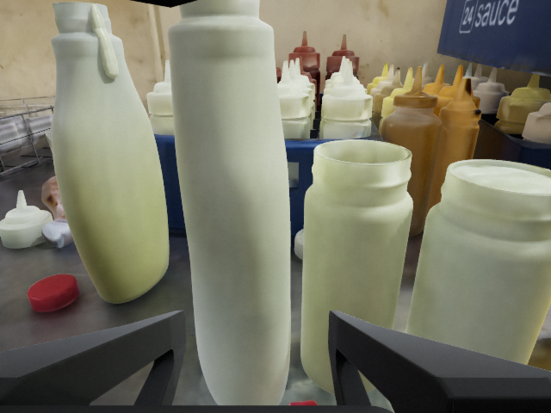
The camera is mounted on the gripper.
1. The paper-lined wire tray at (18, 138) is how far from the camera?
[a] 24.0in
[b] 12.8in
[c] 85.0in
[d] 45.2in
a
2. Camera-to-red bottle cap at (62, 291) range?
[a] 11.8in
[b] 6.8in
a
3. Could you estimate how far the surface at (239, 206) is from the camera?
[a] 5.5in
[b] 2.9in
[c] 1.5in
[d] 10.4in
a
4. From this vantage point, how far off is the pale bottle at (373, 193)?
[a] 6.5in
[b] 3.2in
a
